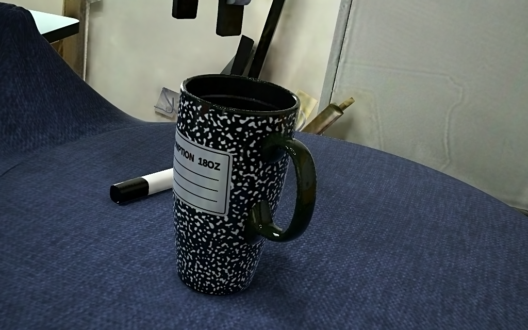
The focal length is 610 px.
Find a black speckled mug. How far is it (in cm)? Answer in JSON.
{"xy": [237, 202], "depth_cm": 42.9}
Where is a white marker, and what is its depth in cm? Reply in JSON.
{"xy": [160, 182], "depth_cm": 61.2}
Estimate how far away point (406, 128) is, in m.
1.427
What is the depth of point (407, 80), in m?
1.386
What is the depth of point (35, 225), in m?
0.527
